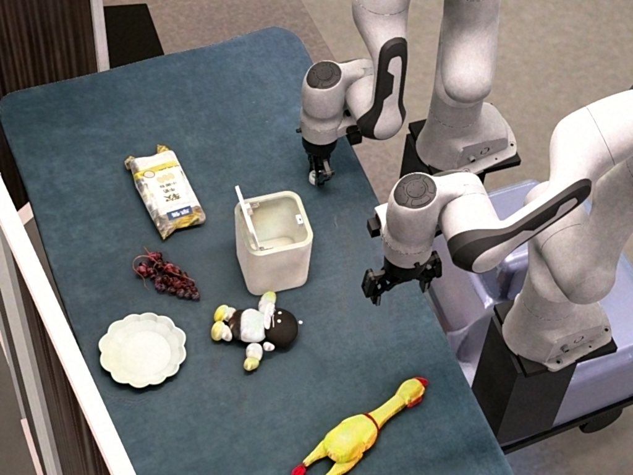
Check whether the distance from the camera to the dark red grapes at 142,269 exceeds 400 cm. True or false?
false
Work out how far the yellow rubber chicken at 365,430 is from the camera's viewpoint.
~279 cm
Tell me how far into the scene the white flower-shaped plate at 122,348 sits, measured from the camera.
~292 cm
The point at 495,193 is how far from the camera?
~317 cm
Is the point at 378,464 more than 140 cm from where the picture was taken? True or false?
true
